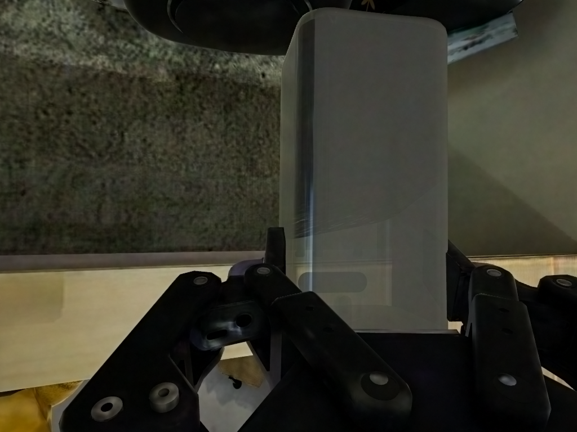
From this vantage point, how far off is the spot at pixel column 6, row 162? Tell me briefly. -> Its depth is about 46 cm.
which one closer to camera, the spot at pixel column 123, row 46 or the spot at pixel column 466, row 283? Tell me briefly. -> The spot at pixel column 466, row 283 is the nearer one.
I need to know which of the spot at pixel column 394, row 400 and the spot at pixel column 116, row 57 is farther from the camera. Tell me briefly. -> The spot at pixel column 116, row 57 is deeper.
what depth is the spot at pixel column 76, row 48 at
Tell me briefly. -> Depth: 49 cm.
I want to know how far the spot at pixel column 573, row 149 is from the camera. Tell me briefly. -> Approximately 50 cm.
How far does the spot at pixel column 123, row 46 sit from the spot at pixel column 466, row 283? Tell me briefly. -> They're about 54 cm apart.
